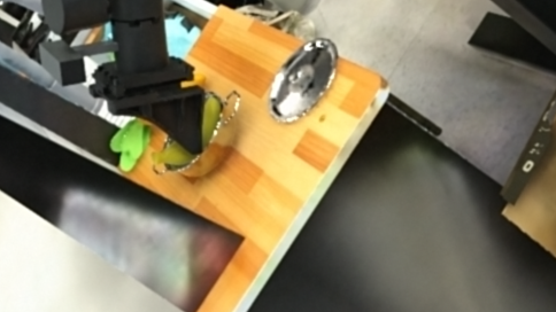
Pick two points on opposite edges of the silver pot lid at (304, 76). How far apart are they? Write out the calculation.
Actual size ≈ 9.8 cm
Edge pixels: (276, 120), (329, 40)
Apparent size = √((329 − 276)² + (120 − 40)²) = 96 px
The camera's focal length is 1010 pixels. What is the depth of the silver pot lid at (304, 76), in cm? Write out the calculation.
Distance from the camera = focal length × actual size / apparent size = 1010 × 9.8 / 96 = 103.1 cm
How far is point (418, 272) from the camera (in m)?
1.052
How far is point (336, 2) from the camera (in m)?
2.186
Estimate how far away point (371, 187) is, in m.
1.007
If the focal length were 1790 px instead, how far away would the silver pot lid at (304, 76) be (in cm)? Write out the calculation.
Distance from the camera = focal length × actual size / apparent size = 1790 × 9.8 / 96 = 182.7 cm
